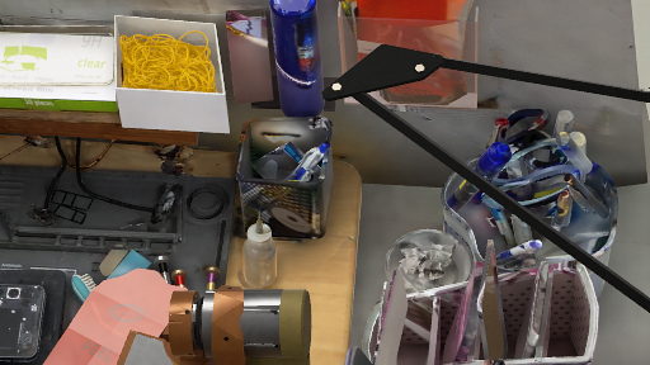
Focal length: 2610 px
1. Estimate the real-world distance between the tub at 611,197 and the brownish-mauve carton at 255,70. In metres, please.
0.34 metres
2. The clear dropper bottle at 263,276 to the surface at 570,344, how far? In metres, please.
0.28 metres
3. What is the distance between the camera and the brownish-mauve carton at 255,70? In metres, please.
2.29 metres
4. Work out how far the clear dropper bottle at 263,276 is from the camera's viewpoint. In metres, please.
2.29 metres
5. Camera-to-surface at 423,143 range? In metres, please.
2.02 metres
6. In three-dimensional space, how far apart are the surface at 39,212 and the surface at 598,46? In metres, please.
0.52 metres
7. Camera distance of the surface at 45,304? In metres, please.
2.28 metres
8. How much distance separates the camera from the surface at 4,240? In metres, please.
2.33 metres
